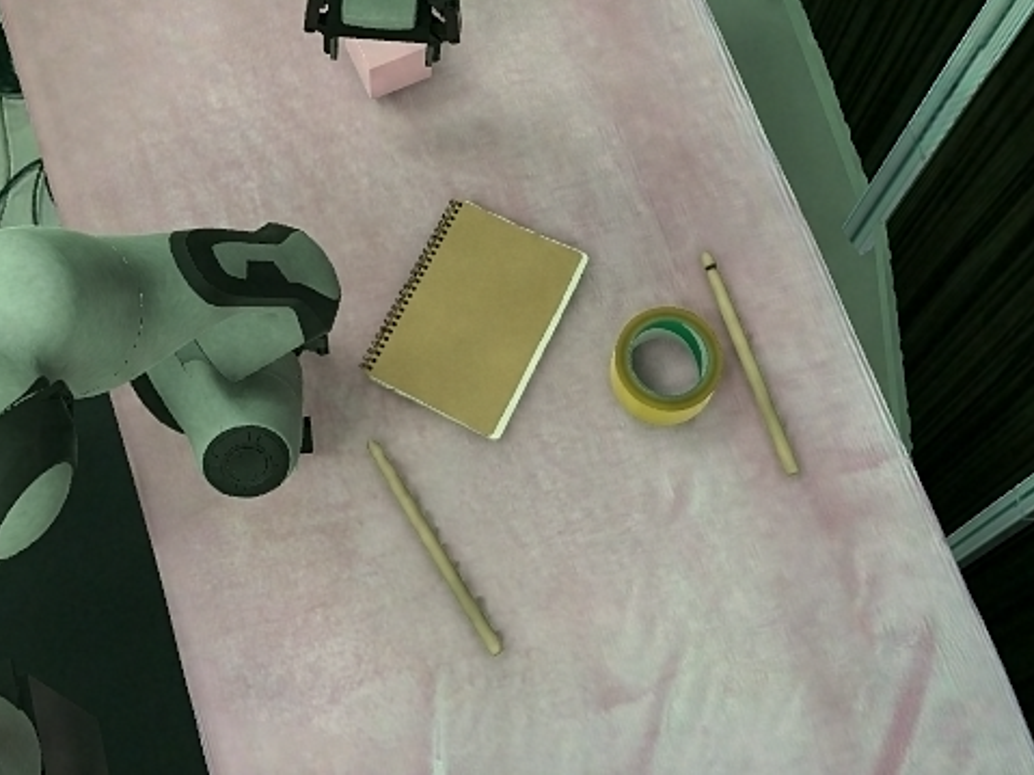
The real-world width of the yellow tape roll seen at <683, 409> is close to 0.1 m.
A ruler laid along the brown spiral notebook seen at <467, 305> would read about 0.2 m.
The photo places the wooden drumstick seen at <452, 579> at a depth of 1.5 m.
